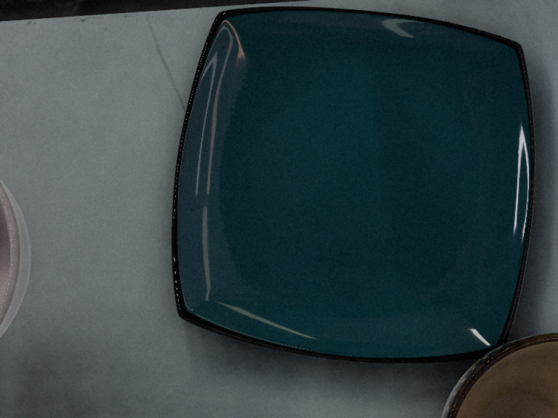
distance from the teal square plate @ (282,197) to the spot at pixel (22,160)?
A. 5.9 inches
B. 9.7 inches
A. 5.9 inches
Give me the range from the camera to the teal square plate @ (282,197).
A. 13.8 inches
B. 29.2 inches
A. 13.8 inches
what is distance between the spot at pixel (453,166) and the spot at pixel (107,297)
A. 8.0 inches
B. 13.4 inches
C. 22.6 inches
A. 8.0 inches
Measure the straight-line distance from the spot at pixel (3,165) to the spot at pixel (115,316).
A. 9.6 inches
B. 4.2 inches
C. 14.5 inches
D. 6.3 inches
B. 4.2 inches
